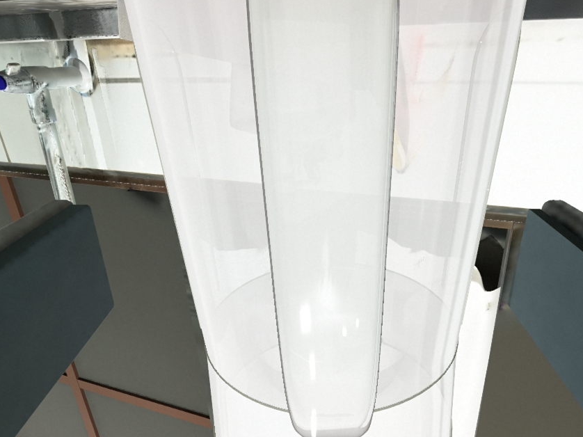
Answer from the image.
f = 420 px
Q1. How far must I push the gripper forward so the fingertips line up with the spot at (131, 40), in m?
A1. 0.328 m

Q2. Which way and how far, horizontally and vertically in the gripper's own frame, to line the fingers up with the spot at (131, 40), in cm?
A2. left 15.6 cm, up 3.7 cm

